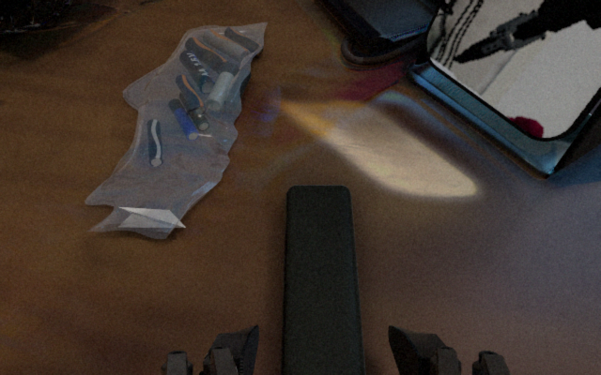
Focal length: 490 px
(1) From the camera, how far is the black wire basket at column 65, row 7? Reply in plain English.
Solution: About 0.498 m.
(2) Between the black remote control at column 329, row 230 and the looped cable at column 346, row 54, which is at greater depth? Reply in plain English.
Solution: The more distant is the looped cable.
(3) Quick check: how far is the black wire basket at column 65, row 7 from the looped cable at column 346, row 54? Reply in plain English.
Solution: Around 0.295 m, point to point.
